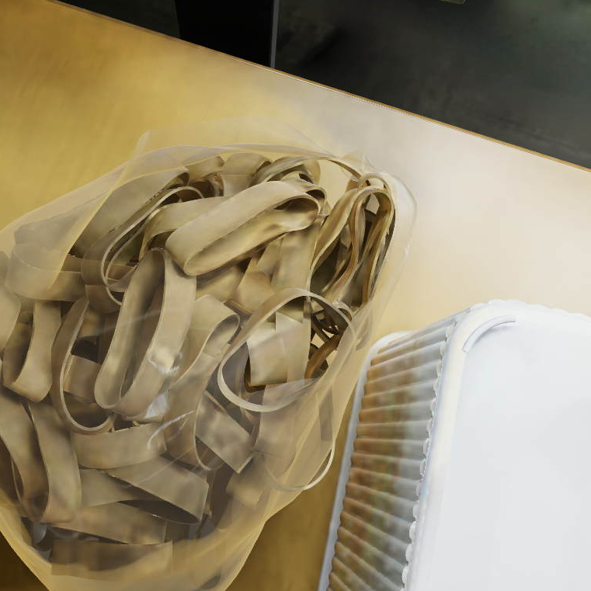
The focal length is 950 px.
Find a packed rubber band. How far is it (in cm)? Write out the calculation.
Pixel: (220, 245)
Edge pixels: (171, 256), (307, 194)
Apparent span = sqrt((307 - 171)^2 + (256 - 194)^2) = 149 px
True span: about 5.4 cm
Depth = focal length * true span / apparent span = 950 * 5.4 / 149 = 34.4 cm
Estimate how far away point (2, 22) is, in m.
0.513
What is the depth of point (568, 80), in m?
1.239
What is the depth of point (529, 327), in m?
0.288
